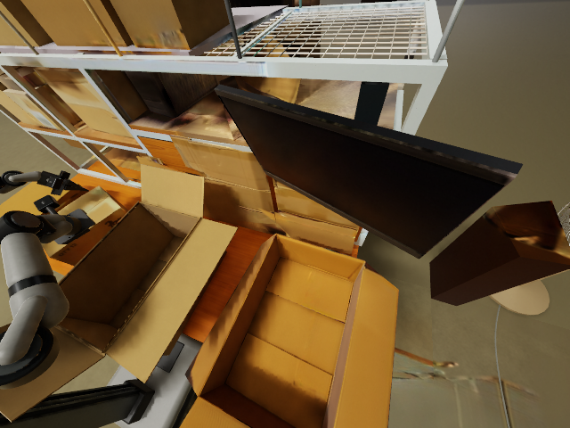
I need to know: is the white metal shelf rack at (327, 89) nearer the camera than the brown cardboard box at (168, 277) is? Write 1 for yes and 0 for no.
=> 0
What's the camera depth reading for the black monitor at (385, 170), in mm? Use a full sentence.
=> In camera coordinates, the black monitor at (385, 170) has a depth of 269 millimetres.
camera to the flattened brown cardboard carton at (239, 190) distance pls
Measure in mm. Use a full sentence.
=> From the lens, the flattened brown cardboard carton at (239, 190) is about 755 millimetres away.
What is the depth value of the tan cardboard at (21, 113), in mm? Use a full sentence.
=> From where the picture was taken, the tan cardboard at (21, 113) is about 958 millimetres away.
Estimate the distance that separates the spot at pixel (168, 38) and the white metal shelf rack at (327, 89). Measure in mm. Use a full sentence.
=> In the real scene, the spot at pixel (168, 38) and the white metal shelf rack at (327, 89) are separated by 508 millimetres, point to point.
